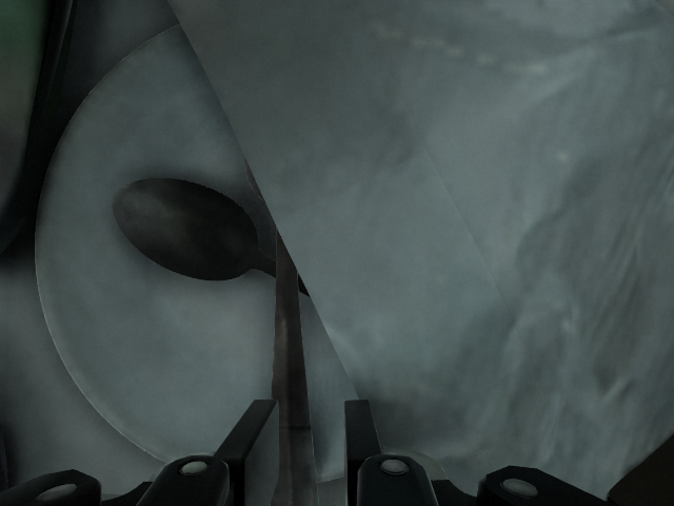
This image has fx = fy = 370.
Operator: How much extra depth does the point at (42, 394) have over the point at (1, 116), in centimetres? A rough figure will do. Spell it out.
Robot: Three centimetres
Operator: Is it the point at (512, 248) or the spoon at (195, 240) that's closer to the camera?
Robot: The point at (512, 248)
Operator: Quick sanity check: the point at (135, 222) more than 7 centimetres out from the camera?
Robot: Yes
